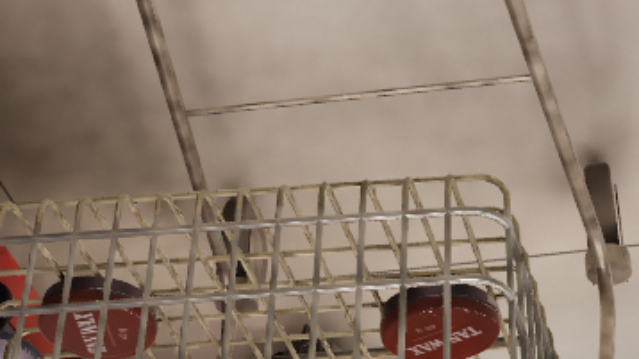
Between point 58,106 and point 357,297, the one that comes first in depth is point 357,297.
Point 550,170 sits 4.9 feet from the camera.
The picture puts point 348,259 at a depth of 5.3 feet.
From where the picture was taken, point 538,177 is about 4.9 feet away.
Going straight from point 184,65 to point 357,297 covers 2.5 feet.
